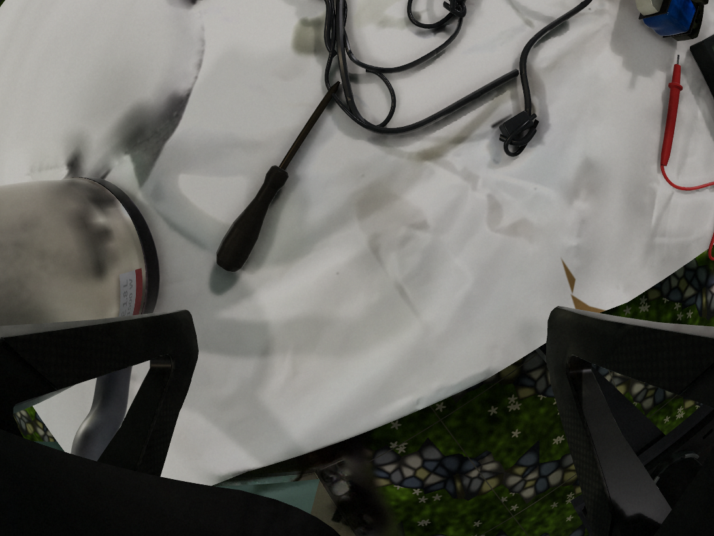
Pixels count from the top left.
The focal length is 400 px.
> Work out how far the black handled screwdriver at (230, 257) is from pixel (215, 97).
around 5.1 inches
> What's the camera depth reading for pixel (397, 310)?
around 12.1 inches
> What distance separates the blue coil motor at (657, 6) from the camera?
around 8.2 inches
> Tell me the distance from the viewpoint to pixel (129, 147).
around 12.0 inches
